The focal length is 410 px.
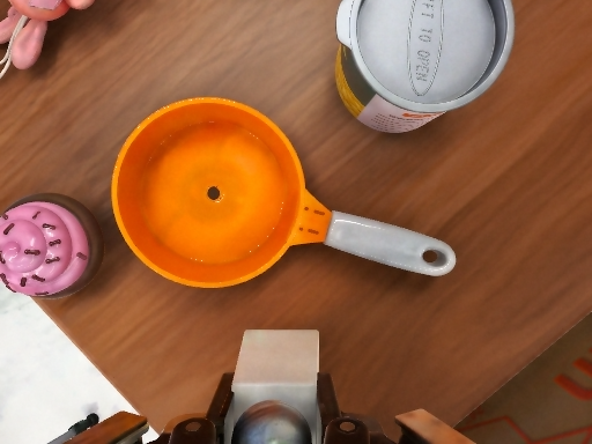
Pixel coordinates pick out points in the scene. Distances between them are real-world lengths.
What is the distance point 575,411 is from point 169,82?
0.281m

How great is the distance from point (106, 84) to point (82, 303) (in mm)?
119

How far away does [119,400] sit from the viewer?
3.277 feet

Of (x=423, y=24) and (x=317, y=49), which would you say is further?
(x=317, y=49)

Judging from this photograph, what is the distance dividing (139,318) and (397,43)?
190 millimetres

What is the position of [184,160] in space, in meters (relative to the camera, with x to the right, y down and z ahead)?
(-0.058, -0.032, 0.214)

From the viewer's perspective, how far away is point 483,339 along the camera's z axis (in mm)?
229

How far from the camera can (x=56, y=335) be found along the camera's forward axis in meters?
0.989

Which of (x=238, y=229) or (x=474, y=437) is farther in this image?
(x=474, y=437)

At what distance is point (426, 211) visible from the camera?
225 mm

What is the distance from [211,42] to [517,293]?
0.707 ft

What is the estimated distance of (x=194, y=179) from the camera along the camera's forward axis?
0.707ft

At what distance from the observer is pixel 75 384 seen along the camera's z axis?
39.21 inches

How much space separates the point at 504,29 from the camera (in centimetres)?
16.4

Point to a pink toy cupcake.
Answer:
[32, 232]

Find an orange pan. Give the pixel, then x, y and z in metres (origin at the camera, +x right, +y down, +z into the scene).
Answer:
(174,201), at (-0.064, -0.011, 0.215)

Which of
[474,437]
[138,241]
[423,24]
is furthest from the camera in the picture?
[474,437]

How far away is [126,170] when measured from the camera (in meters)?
0.197

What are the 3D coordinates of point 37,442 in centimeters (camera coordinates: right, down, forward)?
(-63.1, 53.8, 100.3)
